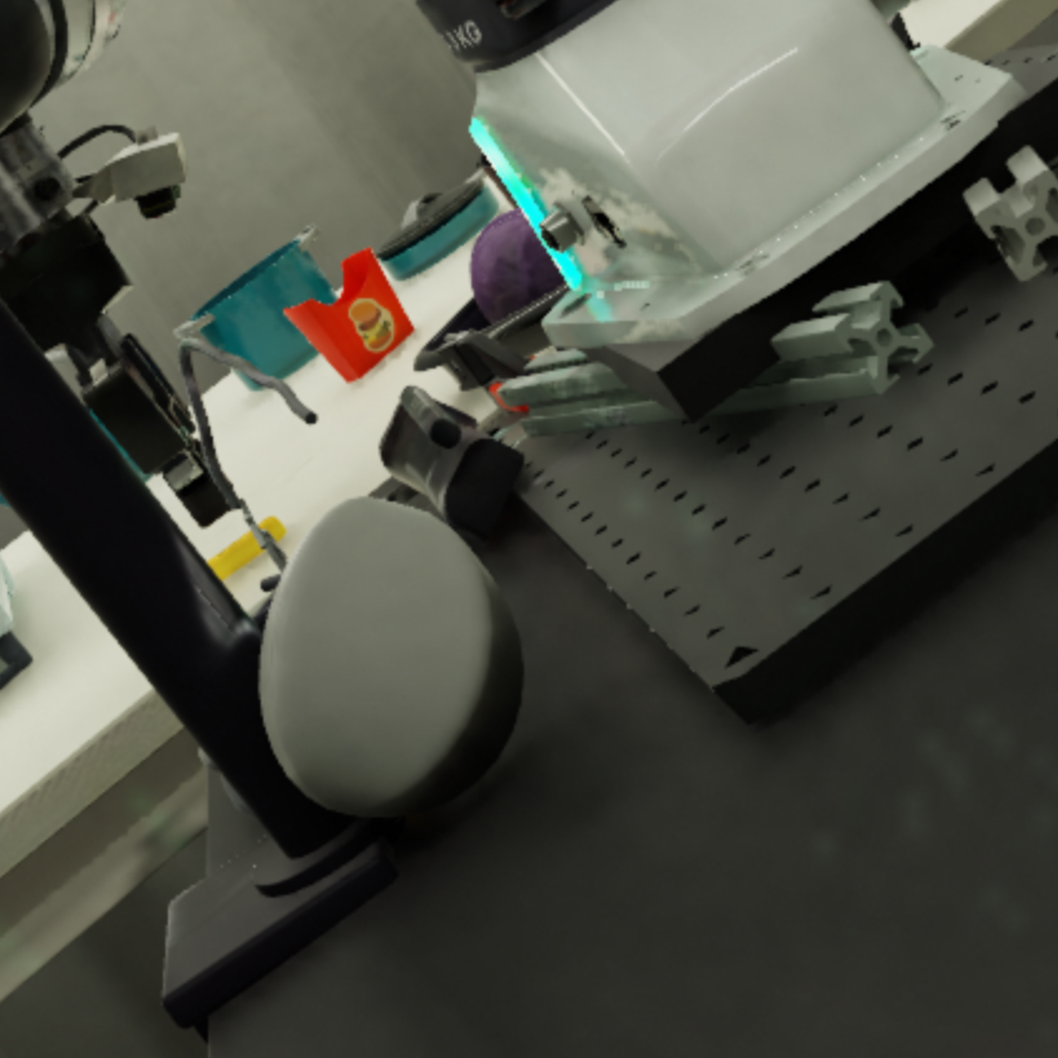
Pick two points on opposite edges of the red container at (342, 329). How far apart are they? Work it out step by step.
Physical span ≈ 7.0 cm
Edges: (316, 349), (391, 287)
Span in pixels = √((391 − 316)² + (349 − 287)²) = 97 px
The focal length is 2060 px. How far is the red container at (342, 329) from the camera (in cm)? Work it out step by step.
Distance from the camera = focal length × physical span ÷ span in pixels = 2060 × 7.0 ÷ 97 = 148.7 cm
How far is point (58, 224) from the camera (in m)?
1.076
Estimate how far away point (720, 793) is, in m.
0.487
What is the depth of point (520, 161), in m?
0.775
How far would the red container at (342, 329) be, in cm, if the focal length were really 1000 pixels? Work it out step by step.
Distance from the camera = focal length × physical span ÷ span in pixels = 1000 × 7.0 ÷ 97 = 72.2 cm
